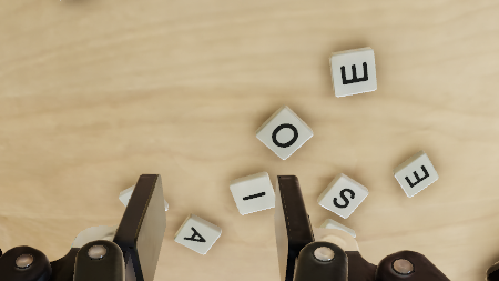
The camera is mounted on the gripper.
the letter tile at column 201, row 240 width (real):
0.7 in.
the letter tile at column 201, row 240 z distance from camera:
7.8 in.
